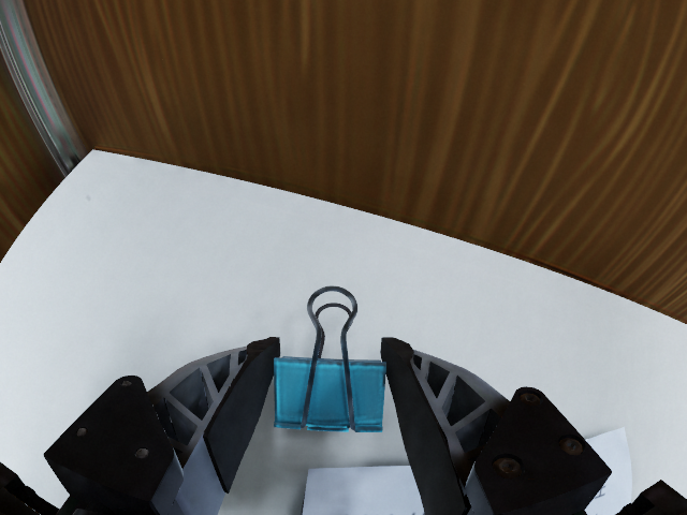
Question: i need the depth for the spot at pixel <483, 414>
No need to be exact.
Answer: The spot at pixel <483, 414> sits 6 centimetres from the camera.

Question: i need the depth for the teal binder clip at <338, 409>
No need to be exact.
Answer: The teal binder clip at <338, 409> sits 11 centimetres from the camera.

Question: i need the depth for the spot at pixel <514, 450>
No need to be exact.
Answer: The spot at pixel <514, 450> sits 4 centimetres from the camera.

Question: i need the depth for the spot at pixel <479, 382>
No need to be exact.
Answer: The spot at pixel <479, 382> sits 7 centimetres from the camera.

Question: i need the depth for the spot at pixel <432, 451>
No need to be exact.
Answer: The spot at pixel <432, 451> sits 6 centimetres from the camera.

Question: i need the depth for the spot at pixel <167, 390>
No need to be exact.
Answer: The spot at pixel <167, 390> sits 7 centimetres from the camera.

